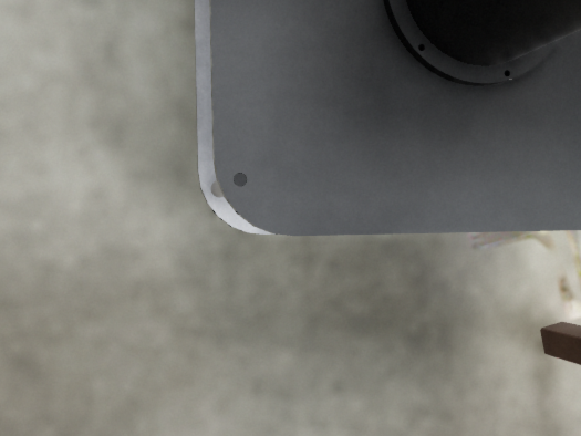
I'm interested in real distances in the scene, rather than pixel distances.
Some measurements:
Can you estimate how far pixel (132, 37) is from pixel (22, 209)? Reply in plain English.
Pixel (22, 209) and pixel (132, 37) are 0.300 metres apart.

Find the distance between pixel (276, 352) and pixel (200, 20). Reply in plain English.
A string stretched from pixel (276, 352) to pixel (200, 20) would measure 0.520 metres.

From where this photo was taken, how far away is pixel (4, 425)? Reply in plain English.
Pixel (4, 425) has a depth from the camera of 0.915 metres.

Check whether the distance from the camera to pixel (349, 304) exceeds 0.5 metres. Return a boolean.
true

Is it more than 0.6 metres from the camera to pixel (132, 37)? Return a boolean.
true

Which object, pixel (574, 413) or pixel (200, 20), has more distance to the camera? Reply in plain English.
Between pixel (200, 20) and pixel (574, 413), the one that lies farther from the camera is pixel (574, 413).

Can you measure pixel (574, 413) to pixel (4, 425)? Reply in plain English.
The direct distance between pixel (574, 413) and pixel (4, 425) works out to 0.955 metres.

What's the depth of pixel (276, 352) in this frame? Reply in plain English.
Looking through the camera, pixel (276, 352) is about 1.012 metres away.

